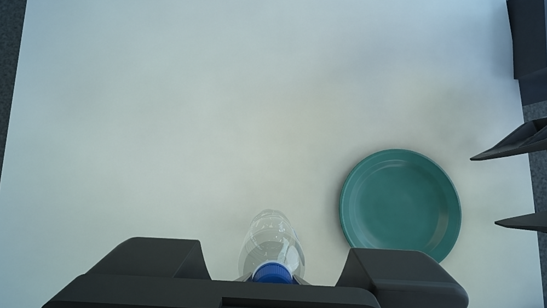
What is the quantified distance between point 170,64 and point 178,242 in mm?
311

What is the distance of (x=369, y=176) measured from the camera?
25.6 centimetres

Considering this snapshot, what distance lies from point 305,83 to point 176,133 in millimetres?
211

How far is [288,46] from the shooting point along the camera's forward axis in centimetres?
27.9

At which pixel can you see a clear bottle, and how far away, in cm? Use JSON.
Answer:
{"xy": [276, 236], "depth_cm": 15.3}

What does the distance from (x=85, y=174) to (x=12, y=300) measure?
7.49 inches

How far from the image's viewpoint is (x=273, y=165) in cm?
26.3

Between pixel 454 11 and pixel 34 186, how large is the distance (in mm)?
698

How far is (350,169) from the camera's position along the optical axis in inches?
10.41

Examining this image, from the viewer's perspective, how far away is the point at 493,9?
0.956ft

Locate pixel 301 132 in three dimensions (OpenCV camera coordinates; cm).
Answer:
(4.3, -3.3, 26.8)

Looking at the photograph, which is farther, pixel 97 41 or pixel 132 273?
pixel 97 41

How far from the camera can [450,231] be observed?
0.807ft

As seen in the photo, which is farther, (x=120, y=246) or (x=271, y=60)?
(x=271, y=60)

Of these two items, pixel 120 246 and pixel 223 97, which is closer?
pixel 120 246

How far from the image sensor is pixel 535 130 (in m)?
0.202

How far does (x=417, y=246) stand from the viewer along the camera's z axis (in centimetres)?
25.0

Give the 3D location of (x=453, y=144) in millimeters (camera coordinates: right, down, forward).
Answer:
(275, -14, 271)
